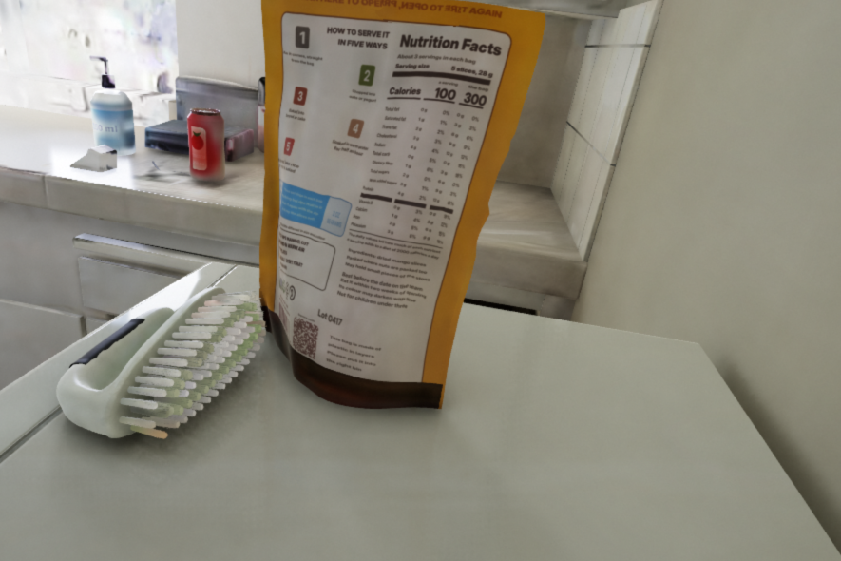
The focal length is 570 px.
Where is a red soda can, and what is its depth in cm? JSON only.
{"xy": [201, 120], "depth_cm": 100.8}
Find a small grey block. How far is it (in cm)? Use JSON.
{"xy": [102, 158], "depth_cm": 101.5}
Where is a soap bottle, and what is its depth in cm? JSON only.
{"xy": [120, 120], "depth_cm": 113.0}
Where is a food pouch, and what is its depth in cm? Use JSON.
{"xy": [351, 135], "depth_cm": 28.0}
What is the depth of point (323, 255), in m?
0.285
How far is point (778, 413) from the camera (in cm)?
33.3
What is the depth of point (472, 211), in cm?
26.2
